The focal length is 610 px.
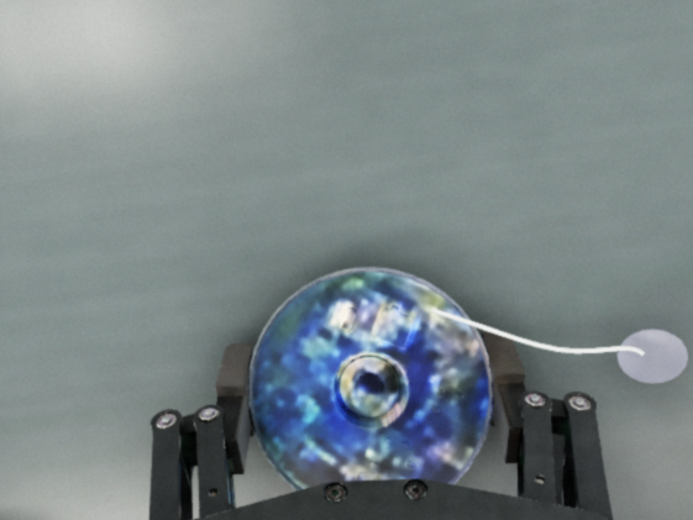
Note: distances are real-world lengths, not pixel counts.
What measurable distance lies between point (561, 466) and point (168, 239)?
13.0 cm

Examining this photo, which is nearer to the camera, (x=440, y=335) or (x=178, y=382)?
(x=440, y=335)

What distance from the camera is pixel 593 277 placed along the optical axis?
18.9cm

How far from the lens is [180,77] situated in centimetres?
19.5

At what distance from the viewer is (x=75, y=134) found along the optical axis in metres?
0.194

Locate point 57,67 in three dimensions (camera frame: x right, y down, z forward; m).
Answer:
(-0.094, -0.063, 0.196)

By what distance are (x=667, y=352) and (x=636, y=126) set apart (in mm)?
76

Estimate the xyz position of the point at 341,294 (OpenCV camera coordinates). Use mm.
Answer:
(-1, 9, 163)

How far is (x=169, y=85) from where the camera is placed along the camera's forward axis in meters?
0.195

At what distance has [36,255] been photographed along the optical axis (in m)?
0.193

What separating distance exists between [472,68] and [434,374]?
0.322ft

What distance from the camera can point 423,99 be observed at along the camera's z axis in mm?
193

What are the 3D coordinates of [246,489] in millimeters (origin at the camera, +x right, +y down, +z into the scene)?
(-31, 71, 187)

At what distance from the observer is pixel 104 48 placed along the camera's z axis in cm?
19.6

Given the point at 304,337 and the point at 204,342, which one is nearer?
the point at 304,337

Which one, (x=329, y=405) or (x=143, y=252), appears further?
(x=143, y=252)

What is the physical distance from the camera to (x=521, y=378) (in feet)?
0.513

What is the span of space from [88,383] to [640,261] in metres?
0.176

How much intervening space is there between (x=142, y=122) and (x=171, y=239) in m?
0.039

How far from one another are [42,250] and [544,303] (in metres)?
0.159

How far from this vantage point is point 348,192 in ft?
0.629
